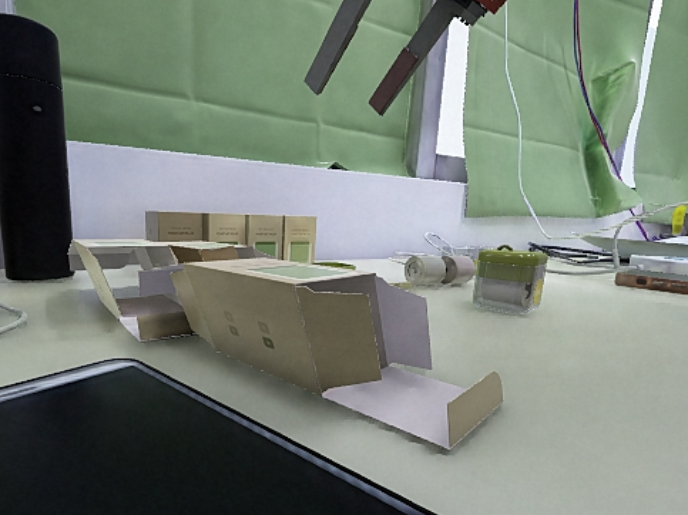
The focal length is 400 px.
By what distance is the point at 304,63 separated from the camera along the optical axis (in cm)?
73.0

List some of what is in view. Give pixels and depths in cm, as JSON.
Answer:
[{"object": "open cream box", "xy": [165, 309], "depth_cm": 25.6}, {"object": "black thermos flask", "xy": [24, 175], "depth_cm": 30.9}, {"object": "clear jar", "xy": [507, 295], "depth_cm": 32.6}]

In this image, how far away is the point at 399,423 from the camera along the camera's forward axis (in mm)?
131

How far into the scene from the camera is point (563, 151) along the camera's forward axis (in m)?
1.064

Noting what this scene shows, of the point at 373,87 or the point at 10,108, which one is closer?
the point at 10,108

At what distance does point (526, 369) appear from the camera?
20.4 cm

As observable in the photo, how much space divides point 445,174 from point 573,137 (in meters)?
0.393

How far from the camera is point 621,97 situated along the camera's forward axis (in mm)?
1126

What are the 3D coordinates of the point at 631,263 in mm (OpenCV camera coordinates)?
(378, 16, 622)

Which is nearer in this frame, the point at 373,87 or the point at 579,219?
the point at 373,87

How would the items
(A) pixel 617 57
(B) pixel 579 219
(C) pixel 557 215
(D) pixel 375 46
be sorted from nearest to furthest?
(D) pixel 375 46 → (C) pixel 557 215 → (B) pixel 579 219 → (A) pixel 617 57

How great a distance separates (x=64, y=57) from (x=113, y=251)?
0.379 m

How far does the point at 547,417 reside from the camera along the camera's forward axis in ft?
0.503

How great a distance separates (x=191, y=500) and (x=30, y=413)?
0.197 feet

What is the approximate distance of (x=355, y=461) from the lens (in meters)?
0.110

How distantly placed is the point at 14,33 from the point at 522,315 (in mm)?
463

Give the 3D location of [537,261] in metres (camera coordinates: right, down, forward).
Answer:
(0.135, 0.006, 0.322)

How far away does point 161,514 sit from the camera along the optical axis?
62 mm
